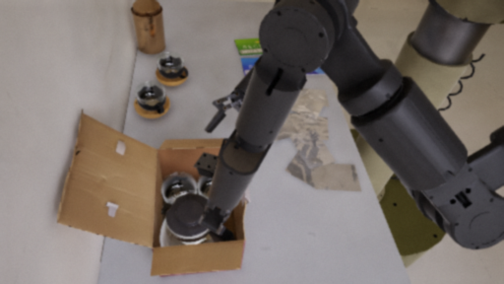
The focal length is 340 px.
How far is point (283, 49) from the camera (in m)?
0.269
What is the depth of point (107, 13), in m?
0.759
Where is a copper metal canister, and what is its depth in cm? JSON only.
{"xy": [149, 35], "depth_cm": 101.9}
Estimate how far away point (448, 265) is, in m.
1.481
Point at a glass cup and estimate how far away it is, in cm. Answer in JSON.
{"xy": [149, 98], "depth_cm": 91.4}
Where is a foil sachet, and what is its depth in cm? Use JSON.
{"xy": [310, 109], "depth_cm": 96.5}
